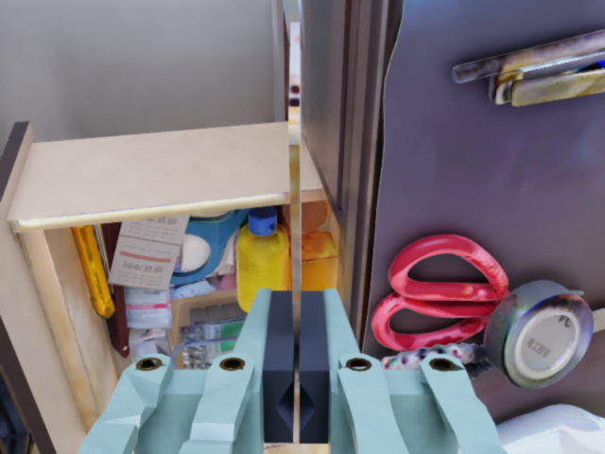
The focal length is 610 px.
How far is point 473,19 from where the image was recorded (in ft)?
0.887

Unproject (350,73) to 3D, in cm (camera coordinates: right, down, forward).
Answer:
(3.1, -10.1, 40.2)

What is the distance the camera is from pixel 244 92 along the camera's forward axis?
824 mm

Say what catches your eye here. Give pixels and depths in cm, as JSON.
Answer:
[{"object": "yellow utility knife", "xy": [93, 278], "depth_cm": 65.0}, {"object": "red scissors", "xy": [466, 302], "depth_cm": 37.3}, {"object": "dark tape roll", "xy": [548, 347], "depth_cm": 37.3}]

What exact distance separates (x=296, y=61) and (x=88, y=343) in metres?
0.593

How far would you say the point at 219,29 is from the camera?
2.522 ft

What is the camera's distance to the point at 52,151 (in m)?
0.585

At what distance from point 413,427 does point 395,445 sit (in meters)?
0.029

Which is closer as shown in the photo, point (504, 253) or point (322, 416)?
point (322, 416)

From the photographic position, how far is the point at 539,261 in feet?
1.222

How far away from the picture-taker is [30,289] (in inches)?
21.30

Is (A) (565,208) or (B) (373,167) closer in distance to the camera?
(B) (373,167)

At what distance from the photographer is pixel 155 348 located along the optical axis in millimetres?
744

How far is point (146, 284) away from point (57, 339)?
116 millimetres

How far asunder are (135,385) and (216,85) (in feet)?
2.343

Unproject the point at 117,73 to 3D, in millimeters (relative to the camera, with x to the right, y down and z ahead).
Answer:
(-234, -195, 777)

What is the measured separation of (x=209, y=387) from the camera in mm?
136

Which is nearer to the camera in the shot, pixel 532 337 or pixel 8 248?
pixel 532 337
